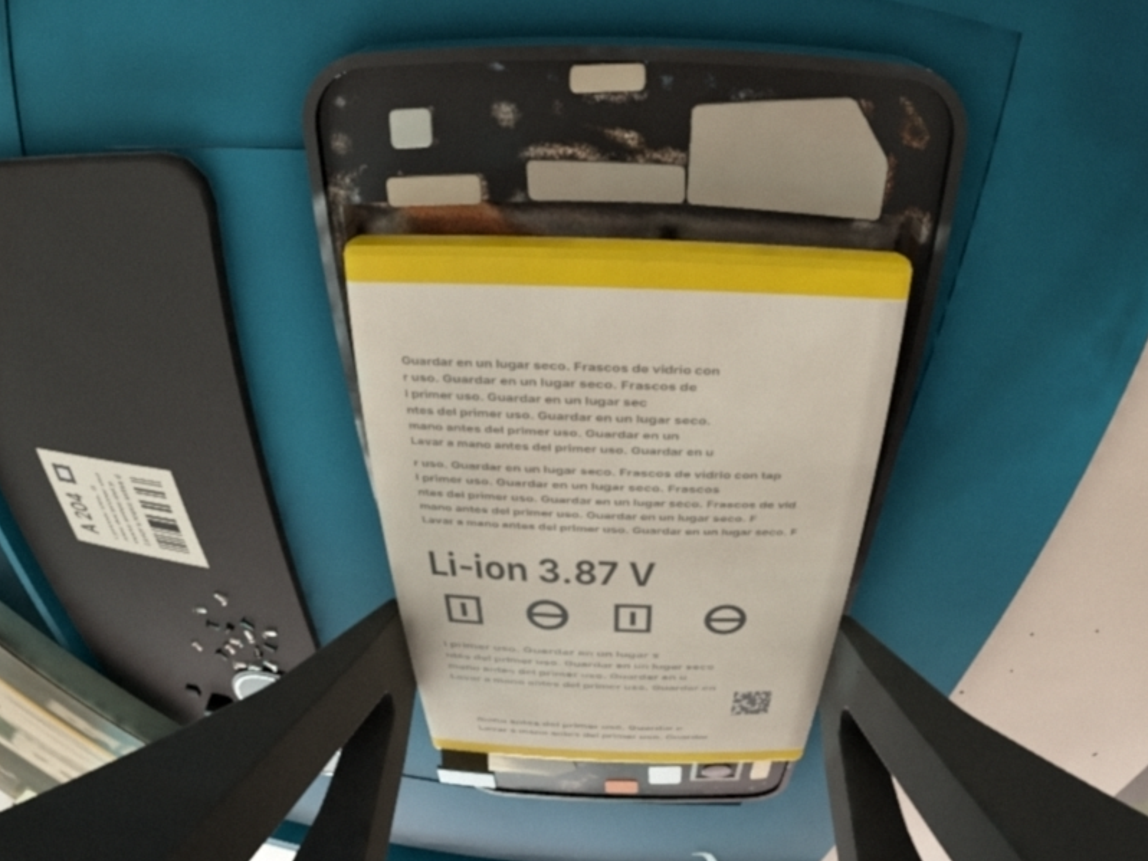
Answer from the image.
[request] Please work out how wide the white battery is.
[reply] The white battery has a width of 2.5 inches.
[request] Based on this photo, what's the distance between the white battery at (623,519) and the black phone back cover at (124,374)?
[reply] Going straight from the white battery at (623,519) to the black phone back cover at (124,374) covers 3.2 inches.
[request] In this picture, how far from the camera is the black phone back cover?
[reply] Looking through the camera, the black phone back cover is about 3.8 inches away.
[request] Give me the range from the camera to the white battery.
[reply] Along the camera's viewing axis, the white battery is 3.6 inches out.
